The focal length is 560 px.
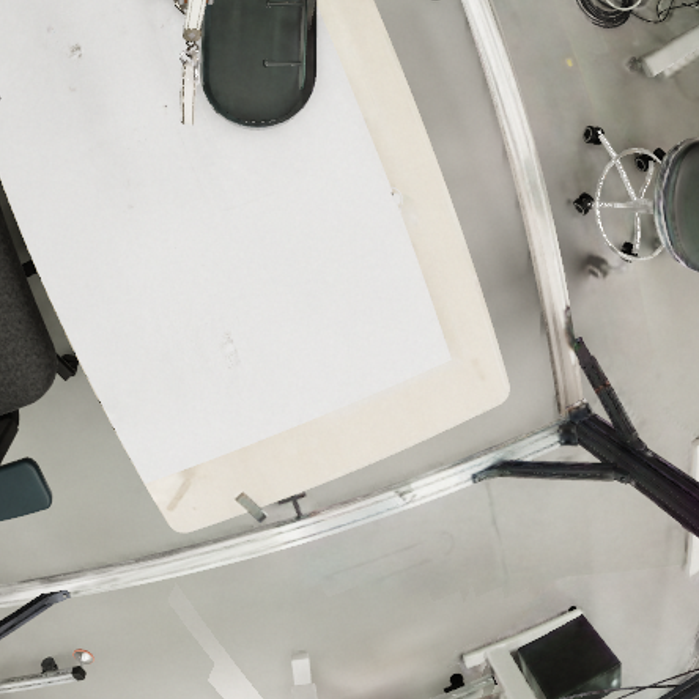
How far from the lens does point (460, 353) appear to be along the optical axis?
85.8cm

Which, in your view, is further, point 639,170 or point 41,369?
point 639,170

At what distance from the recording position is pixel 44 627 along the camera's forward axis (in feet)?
5.124

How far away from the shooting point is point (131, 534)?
1513 mm

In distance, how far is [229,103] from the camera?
67.4cm

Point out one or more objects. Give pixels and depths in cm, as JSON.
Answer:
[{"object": "stool", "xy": [695, 229], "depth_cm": 106.5}, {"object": "black holder", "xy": [266, 81], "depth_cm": 67.5}]

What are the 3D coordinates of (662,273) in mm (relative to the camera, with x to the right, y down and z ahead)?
(1014, -223, 1604)

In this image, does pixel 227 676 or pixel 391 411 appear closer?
pixel 391 411

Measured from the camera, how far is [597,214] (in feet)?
4.631

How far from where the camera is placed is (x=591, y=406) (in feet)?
5.506

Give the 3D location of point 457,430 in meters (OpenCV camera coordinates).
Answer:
(0.314, 0.239, 1.602)

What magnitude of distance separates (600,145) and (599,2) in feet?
1.481

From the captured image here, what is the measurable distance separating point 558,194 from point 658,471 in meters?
0.805

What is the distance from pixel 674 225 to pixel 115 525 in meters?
1.655

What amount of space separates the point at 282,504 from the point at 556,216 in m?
1.133

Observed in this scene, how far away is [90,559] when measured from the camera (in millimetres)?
1515

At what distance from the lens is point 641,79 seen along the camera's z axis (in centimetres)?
141.8

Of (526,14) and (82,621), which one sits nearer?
(526,14)
